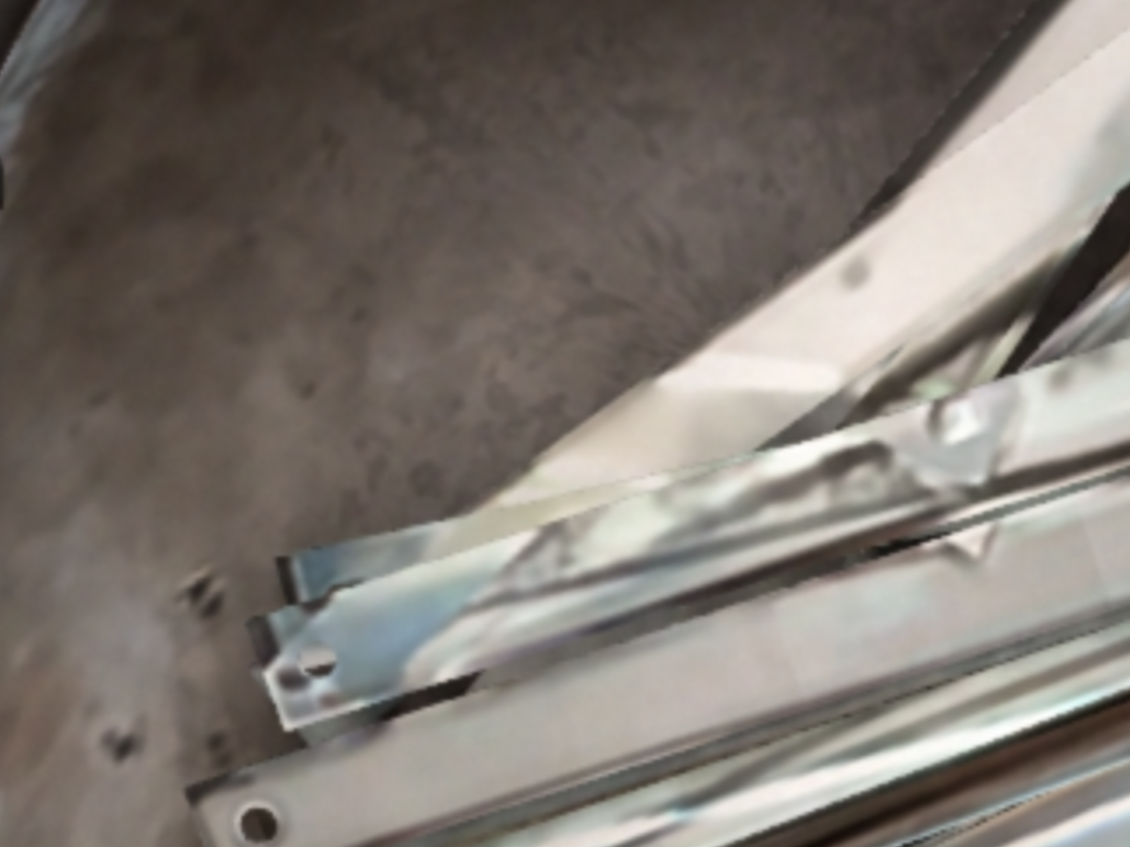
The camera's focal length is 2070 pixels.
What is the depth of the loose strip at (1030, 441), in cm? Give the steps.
True size: about 1.8 cm
Endpoints: (1009, 375), (1046, 489)
Size in the image = sqrt((1046 - 1009)^2 + (489 - 375)^2) = 120 px
Distance = focal length * true size / size in the image = 2070 * 1.8 / 120 = 31.1 cm
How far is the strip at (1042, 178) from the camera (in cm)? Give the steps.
True size: about 1.9 cm
Endpoints: (1001, 119), (1073, 221)
Size in the image = sqrt((1073 - 1001)^2 + (221 - 119)^2) = 125 px
Distance = focal length * true size / size in the image = 2070 * 1.9 / 125 = 31.5 cm
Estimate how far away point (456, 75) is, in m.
0.332
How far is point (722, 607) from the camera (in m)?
0.326
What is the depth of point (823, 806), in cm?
32.6
